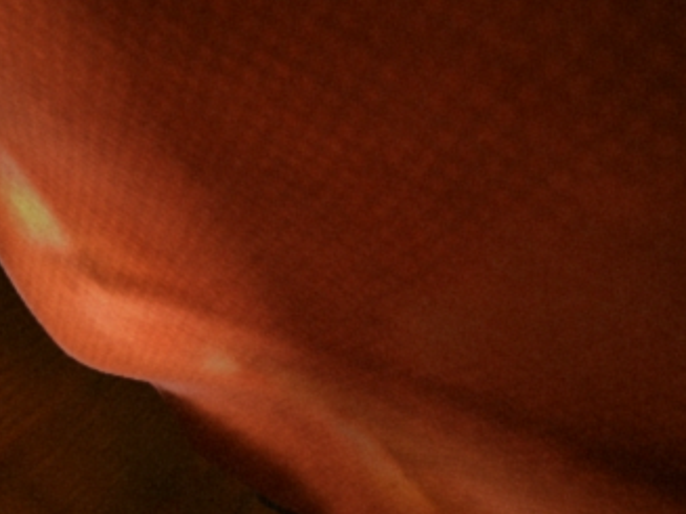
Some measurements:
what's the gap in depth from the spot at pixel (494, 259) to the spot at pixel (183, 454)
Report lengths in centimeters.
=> 6.2 centimetres
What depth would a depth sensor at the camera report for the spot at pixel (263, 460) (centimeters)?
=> 6.9 centimetres
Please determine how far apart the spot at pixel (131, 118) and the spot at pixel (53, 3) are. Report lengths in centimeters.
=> 0.5 centimetres
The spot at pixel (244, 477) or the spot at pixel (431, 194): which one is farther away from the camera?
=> the spot at pixel (244, 477)
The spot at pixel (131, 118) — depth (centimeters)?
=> 2.8 centimetres
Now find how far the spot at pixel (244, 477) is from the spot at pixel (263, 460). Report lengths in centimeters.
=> 0.6 centimetres
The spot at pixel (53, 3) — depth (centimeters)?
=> 2.5 centimetres
